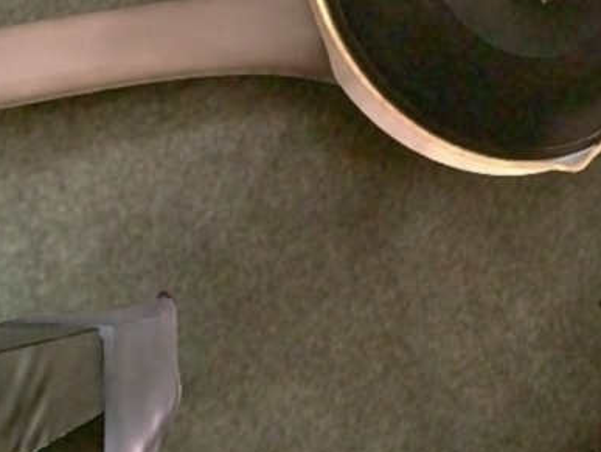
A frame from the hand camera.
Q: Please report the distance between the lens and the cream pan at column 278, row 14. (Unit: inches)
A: 8.9
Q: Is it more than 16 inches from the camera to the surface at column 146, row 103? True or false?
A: False.
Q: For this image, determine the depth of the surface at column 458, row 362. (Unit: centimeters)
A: 25.4
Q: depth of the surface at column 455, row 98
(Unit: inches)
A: 8.8
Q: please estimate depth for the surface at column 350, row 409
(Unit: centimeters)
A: 24.2
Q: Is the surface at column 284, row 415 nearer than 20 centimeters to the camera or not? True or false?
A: False.
